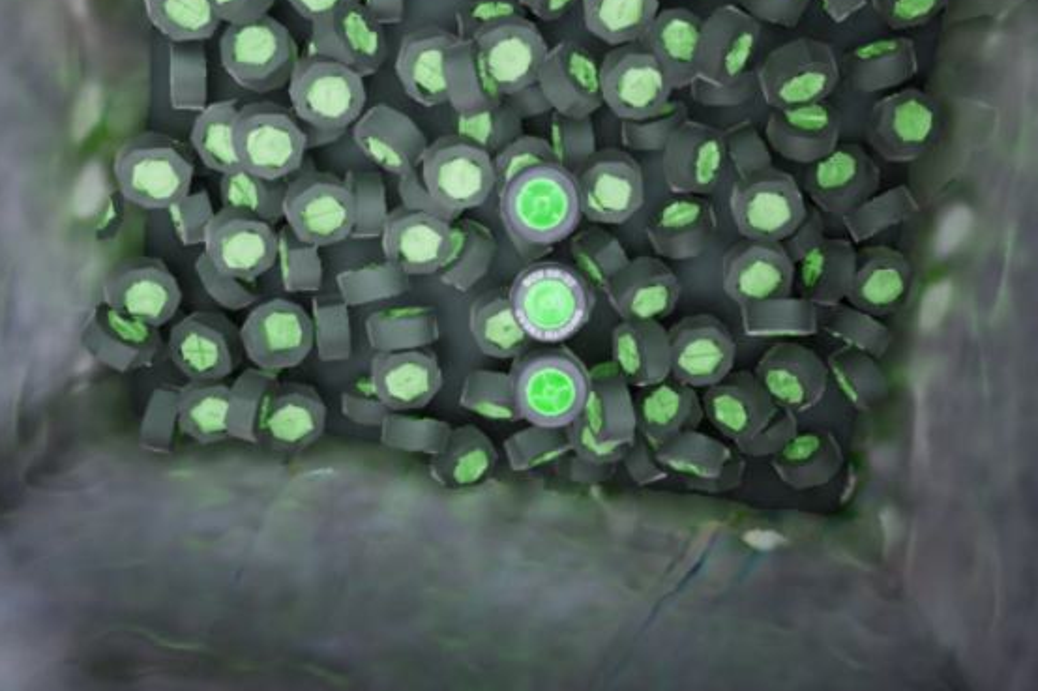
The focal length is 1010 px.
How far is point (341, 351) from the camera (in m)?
0.73
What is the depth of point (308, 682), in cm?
48.0
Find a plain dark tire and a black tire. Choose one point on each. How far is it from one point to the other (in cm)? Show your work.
Plain dark tire: at (574, 208), depth: about 62.3 cm
Black tire: at (533, 330), depth: about 63.7 cm
Gap in the image plane: about 8.0 cm
Depth gap = 63.7 - 62.3 = 1.4 cm
Straight-line distance = sqrt(gap in the image plane^2 + depth gap^2) = sqrt(8.0^2 + 1.4^2) = 8.1 cm
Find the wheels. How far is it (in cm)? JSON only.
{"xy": [268, 148], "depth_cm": 65.9}
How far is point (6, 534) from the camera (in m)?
0.56
